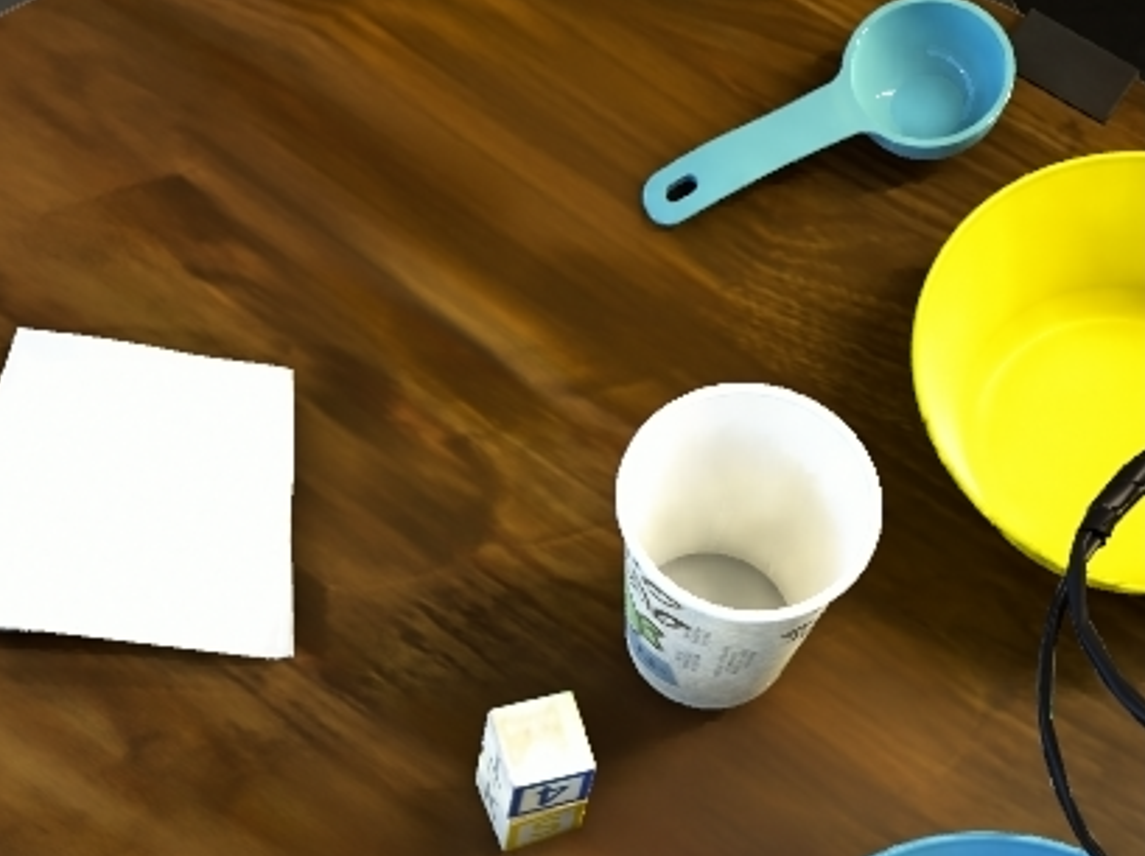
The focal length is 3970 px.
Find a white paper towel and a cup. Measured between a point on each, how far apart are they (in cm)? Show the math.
White paper towel: pixel (172, 555), depth ~ 143.3 cm
Cup: pixel (732, 532), depth ~ 142.3 cm
Gap in the image plane ~ 20.1 cm
Depth gap = 143.3 - 142.3 = 1.0 cm
Distance = sqrt(gap in the image plane**2 + depth gap**2) = sqrt(20.1**2 + 1.0**2) = 20.1 cm
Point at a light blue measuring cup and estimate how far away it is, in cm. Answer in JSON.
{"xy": [956, 68], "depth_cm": 151.2}
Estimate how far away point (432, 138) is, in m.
1.509
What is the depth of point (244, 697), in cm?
142.1
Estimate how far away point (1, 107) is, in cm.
151.2
